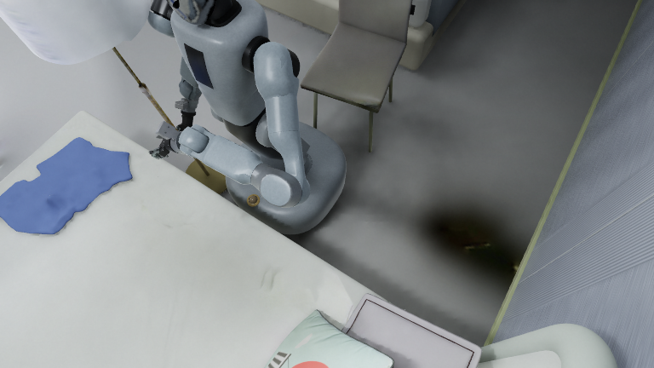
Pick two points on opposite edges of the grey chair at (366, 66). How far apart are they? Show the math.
Actual size ≈ 39.6 cm
Opposite edges: (321, 48), (392, 76)
Size in pixels = √((392 - 321)² + (76 - 48)²) = 76 px
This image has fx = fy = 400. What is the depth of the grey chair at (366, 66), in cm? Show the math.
Depth = focal length · actual size / size in pixels = 400 · 39.6 / 76 = 208.4 cm
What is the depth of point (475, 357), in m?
1.132
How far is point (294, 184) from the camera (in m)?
1.048
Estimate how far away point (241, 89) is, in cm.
118.4
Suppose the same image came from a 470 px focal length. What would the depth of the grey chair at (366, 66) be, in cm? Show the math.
Depth = focal length · actual size / size in pixels = 470 · 39.6 / 76 = 244.9 cm
